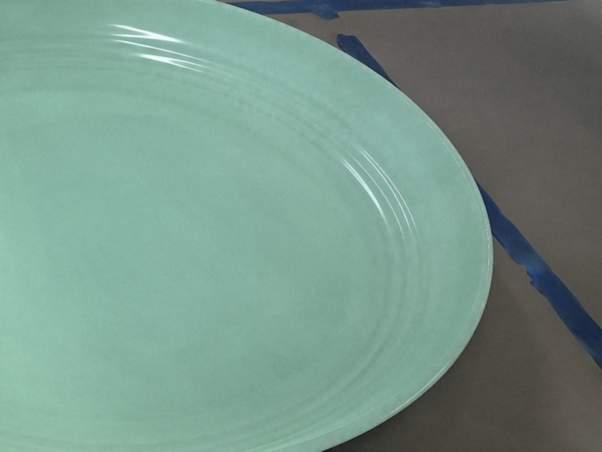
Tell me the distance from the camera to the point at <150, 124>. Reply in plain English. I'd say 33.4 cm.
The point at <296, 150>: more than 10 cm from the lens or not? Yes.
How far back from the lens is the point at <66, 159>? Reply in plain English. It's roughly 31.1 cm from the lens.
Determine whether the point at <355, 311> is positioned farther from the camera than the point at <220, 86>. No.
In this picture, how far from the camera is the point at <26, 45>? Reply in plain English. The depth is 34.6 cm.
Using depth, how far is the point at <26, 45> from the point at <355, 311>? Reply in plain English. About 14.1 cm, straight-line.
